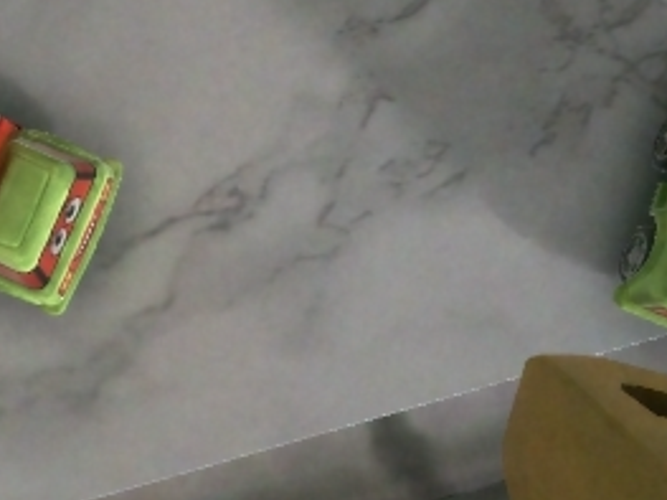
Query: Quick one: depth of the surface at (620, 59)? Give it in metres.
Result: Estimated at 0.210 m.
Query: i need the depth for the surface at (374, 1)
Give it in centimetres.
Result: It's 20.3 cm away.
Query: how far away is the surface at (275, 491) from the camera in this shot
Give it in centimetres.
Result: 21.7 cm or so.
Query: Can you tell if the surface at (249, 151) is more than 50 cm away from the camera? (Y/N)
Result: N
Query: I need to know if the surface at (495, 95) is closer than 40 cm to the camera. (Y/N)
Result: Y
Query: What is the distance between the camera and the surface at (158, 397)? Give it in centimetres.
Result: I'd say 19.7 cm.
